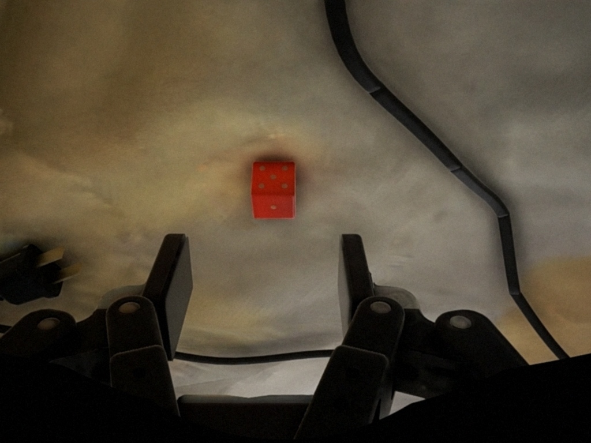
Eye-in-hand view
- what is distance of the black cord at pixel (384, 93) to the camera
- Close to 16.8 centimeters.
- how far away is the surface at (385, 246) from the camera in this shot
- Somewhere near 25.8 centimeters.
- What's the distance from my viewpoint to the surface at (209, 86)?
- Depth: 17.7 centimeters.
- What's farther from the viewpoint: the surface at (359, 117) or the surface at (299, 288)?
- My answer is the surface at (299, 288).
- If you measured from the camera, would the surface at (196, 247) or the surface at (116, 117) be closer?
- Looks like the surface at (116, 117).
- does the camera sit more than 12 centimeters from the surface at (526, 137)
- Yes
